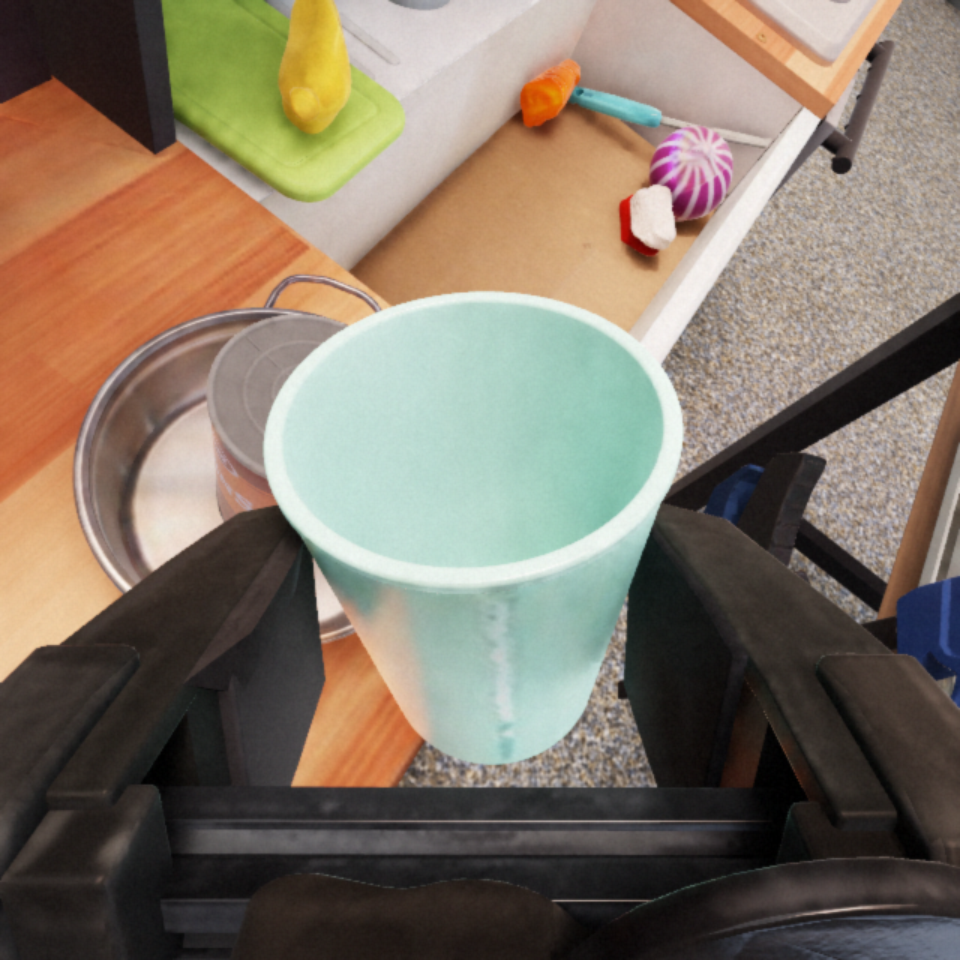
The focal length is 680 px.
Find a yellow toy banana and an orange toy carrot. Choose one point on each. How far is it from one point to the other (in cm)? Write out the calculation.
Yellow toy banana: pixel (320, 75), depth ~ 23.6 cm
Orange toy carrot: pixel (549, 87), depth ~ 41.6 cm
Difference across the image ~ 14.1 cm
Depth difference = 41.6 - 23.6 = 18.0 cm
Total distance = sqrt(difference across the image**2 + depth difference**2) = sqrt(14.1**2 + 18.0**2) = 22.9 cm
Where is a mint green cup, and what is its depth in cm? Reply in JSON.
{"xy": [437, 420], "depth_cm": 10.5}
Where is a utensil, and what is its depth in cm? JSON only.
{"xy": [590, 101], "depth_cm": 45.6}
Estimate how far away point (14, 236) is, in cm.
21.6
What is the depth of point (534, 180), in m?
0.431
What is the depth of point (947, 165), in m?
1.517
